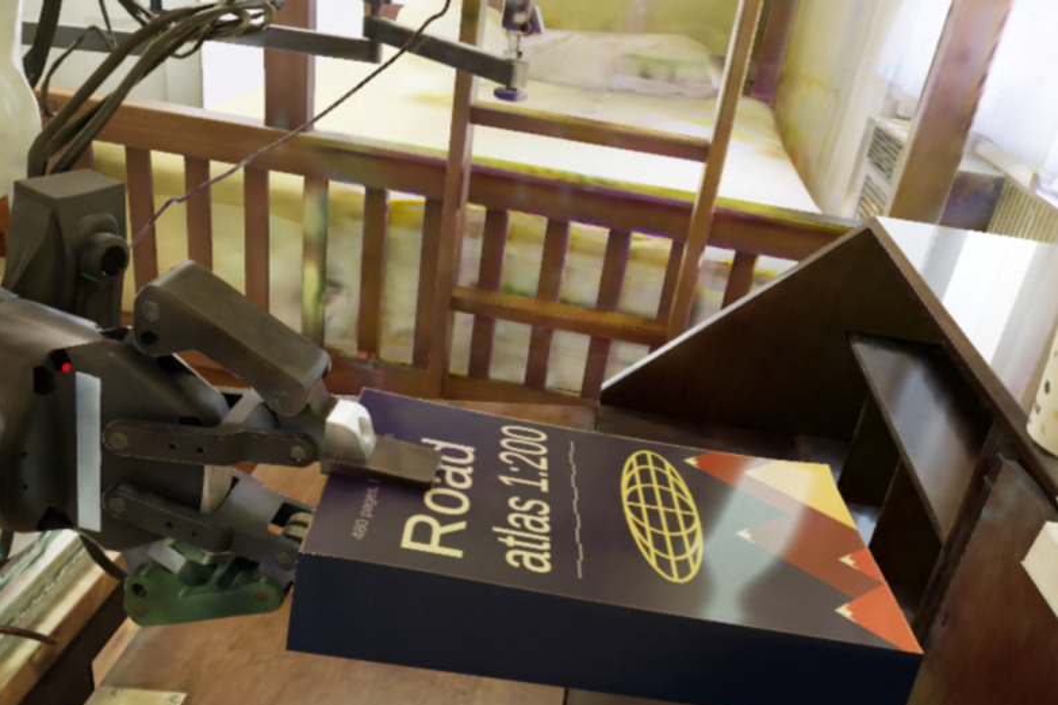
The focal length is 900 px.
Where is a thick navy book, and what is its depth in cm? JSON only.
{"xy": [525, 570], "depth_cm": 27.2}
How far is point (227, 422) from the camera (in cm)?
29.5
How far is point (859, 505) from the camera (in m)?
0.890
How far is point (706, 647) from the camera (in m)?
0.272
